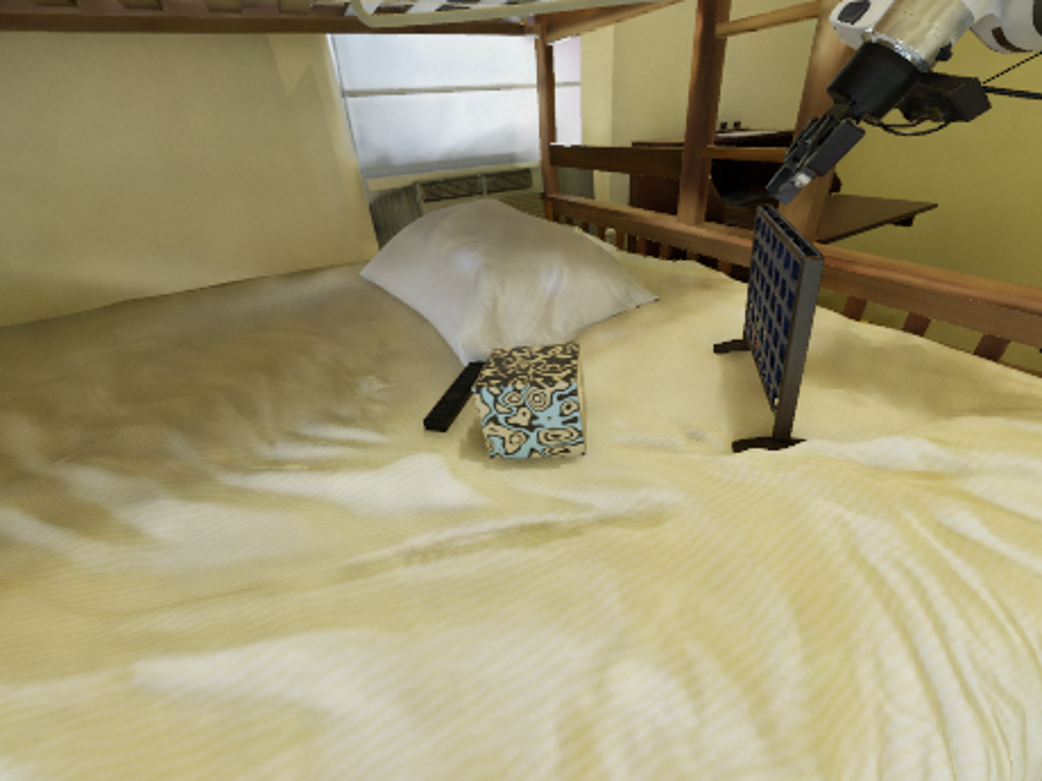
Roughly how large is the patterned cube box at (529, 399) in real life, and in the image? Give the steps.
Real size ≈ 15.0 cm
Endpoints: (525, 346), (534, 457)
Apparent size = √((534 − 525)² + (457 − 346)²) = 111 px
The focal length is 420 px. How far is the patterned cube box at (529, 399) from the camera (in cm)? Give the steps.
Distance from the camera = focal length × real size ÷ apparent size = 420 × 15.0 ÷ 111 = 56.8 cm
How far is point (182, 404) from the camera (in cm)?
63.3
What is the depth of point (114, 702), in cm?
30.3
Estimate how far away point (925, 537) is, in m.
0.366
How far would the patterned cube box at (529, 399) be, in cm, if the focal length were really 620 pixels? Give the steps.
Distance from the camera = focal length × real size ÷ apparent size = 620 × 15.0 ÷ 111 = 83.8 cm
